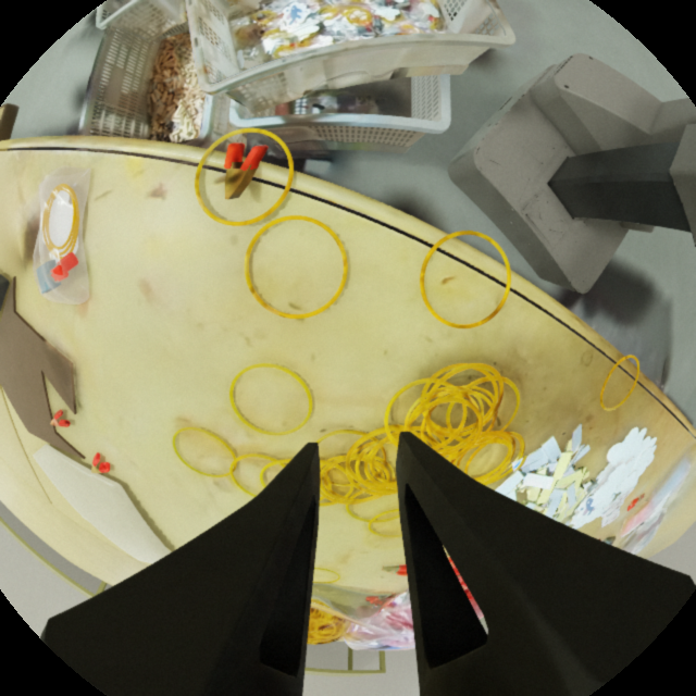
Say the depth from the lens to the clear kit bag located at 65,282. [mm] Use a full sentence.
Looking through the camera, the clear kit bag located at 65,282 is about 111 mm away.
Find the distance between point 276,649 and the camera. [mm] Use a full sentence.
Point 276,649 lies at roughly 39 mm from the camera.
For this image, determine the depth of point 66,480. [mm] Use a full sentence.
The scene depth at point 66,480 is 195 mm.
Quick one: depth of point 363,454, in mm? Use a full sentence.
In camera coordinates, point 363,454 has a depth of 162 mm.
